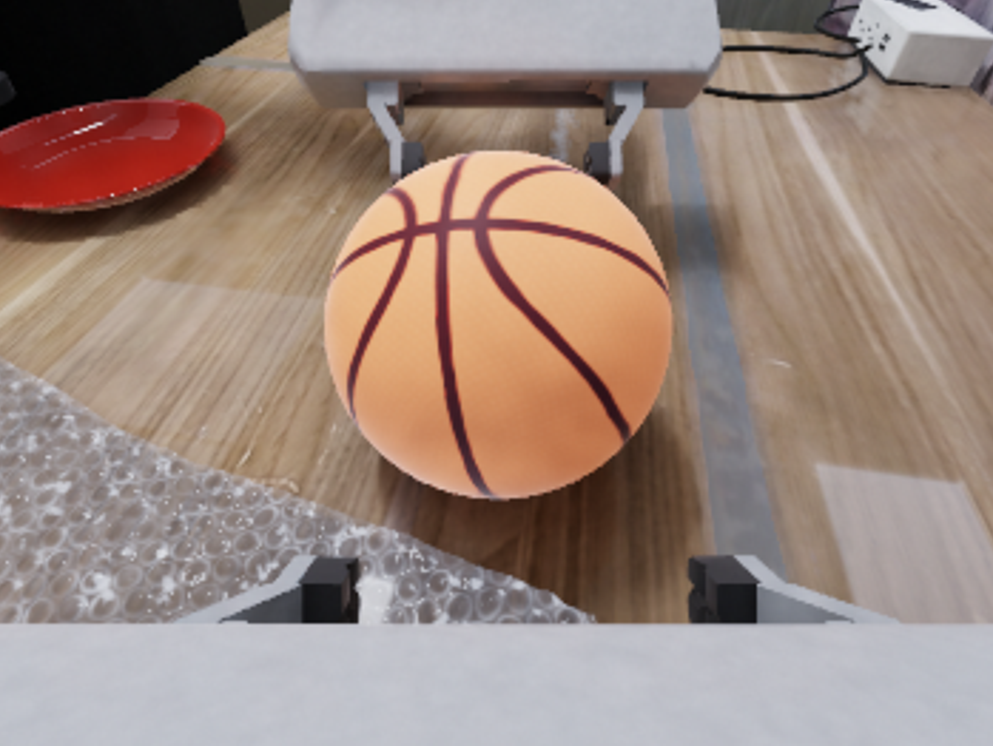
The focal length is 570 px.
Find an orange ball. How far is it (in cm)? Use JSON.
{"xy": [513, 314], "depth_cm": 14.2}
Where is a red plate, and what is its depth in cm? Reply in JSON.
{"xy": [172, 143], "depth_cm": 43.0}
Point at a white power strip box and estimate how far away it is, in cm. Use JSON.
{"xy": [906, 38], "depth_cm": 50.5}
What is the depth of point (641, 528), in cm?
20.5
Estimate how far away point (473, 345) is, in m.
0.143
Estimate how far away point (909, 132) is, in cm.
45.4
